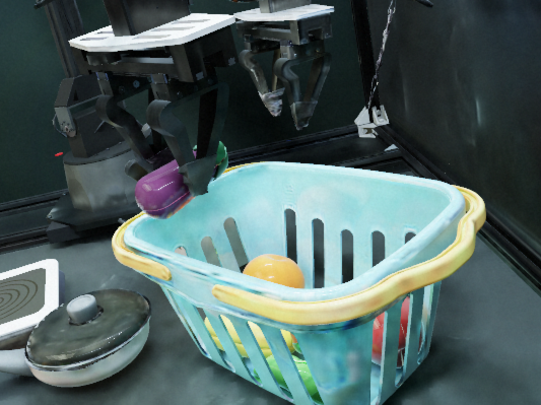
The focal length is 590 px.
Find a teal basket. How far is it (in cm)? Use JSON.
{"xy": [326, 340], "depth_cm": 35.9}
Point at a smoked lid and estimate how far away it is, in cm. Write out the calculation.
Pixel: (53, 347)
Endpoints: (26, 358), (146, 298)
Apparent size = √((146 - 26)² + (358 - 298)²) = 134 px
True size ≈ 11.8 cm
Depth = focal length · true size / apparent size = 590 · 11.8 / 134 = 52.0 cm
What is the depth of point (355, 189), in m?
0.494
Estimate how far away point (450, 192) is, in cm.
41.6
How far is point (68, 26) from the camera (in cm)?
80.3
